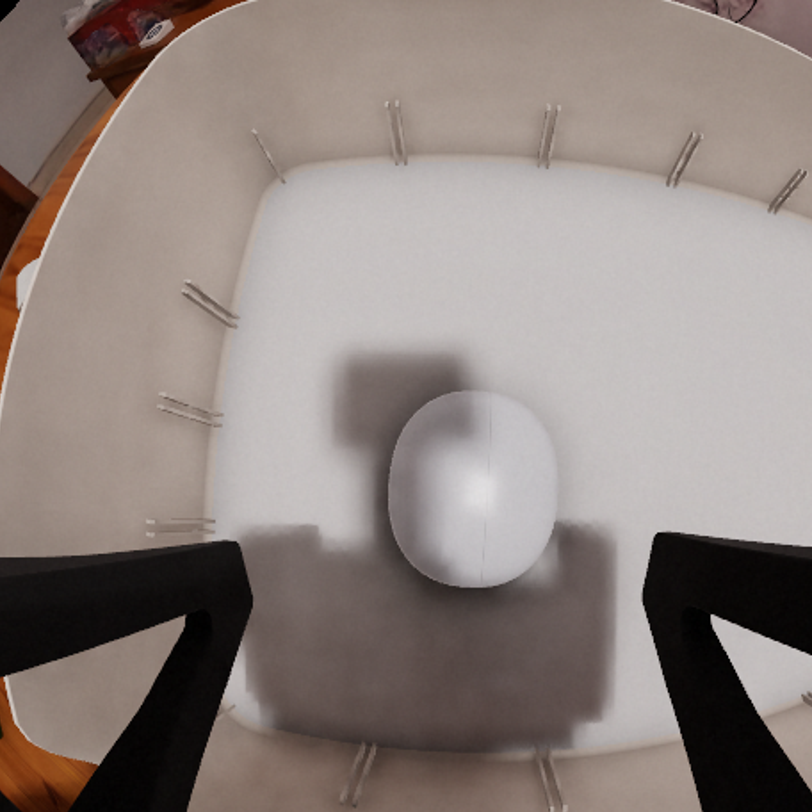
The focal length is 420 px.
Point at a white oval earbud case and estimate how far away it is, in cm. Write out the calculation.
Location: (453, 462)
Endpoints: (473, 391), (473, 587)
Size in the image = 587 − 391 = 196 px
Real size ≈ 5.4 cm
Distance from the camera = focal length × real size ÷ size in the image = 420 × 5.4 ÷ 196 = 11.6 cm
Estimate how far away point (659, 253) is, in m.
0.15
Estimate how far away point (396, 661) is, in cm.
12.3
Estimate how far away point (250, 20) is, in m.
0.08
